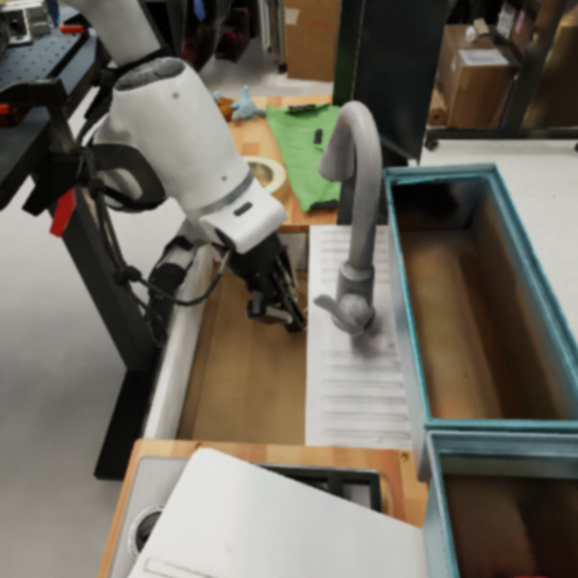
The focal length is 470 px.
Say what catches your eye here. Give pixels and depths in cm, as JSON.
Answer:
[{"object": "tap lever", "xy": [354, 326], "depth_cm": 45.7}, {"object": "gray faucet", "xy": [356, 126], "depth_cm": 40.6}, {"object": "teal planter box", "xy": [475, 284], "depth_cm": 42.1}]

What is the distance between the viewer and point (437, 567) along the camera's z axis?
0.269m

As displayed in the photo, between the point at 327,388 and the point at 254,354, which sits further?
the point at 254,354

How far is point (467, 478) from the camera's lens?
271mm

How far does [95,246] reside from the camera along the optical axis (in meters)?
0.850

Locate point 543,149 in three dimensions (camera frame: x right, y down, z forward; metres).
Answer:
(0.960, -0.522, 1.844)

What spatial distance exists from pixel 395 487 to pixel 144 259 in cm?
123.4

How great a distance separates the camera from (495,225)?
41.0cm

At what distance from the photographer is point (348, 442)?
42.8 cm

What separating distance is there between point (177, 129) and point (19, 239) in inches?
54.59

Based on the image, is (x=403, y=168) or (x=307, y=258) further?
(x=307, y=258)

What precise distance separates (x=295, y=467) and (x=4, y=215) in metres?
1.682

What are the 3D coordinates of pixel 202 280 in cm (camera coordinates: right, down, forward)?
(-12.1, -1.1, 64.7)

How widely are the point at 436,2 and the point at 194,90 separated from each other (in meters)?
0.242

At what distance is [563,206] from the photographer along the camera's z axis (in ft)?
5.247

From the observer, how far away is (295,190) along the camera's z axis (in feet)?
2.311

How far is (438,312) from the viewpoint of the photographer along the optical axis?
0.401 m

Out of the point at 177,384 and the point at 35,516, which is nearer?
the point at 177,384
